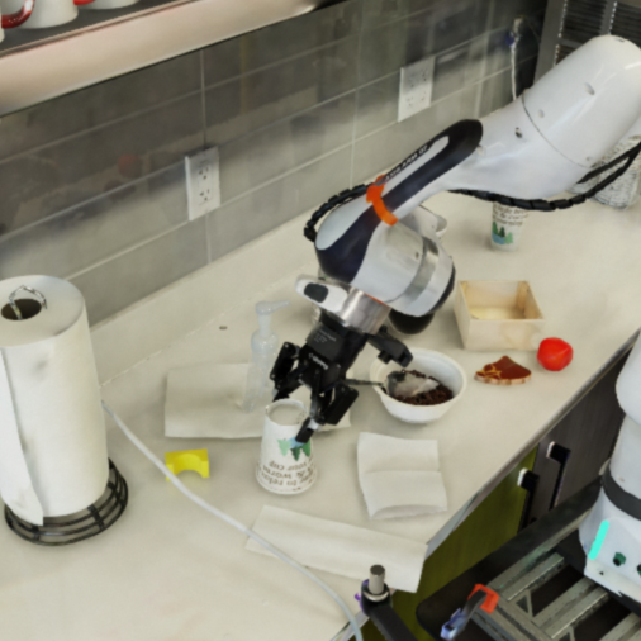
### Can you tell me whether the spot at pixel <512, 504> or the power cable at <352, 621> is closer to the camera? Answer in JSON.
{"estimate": "power cable at <352, 621>"}

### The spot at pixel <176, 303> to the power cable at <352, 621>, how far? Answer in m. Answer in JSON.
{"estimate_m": 0.67}

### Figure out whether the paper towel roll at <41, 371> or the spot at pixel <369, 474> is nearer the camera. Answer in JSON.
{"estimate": "paper towel roll at <41, 371>"}

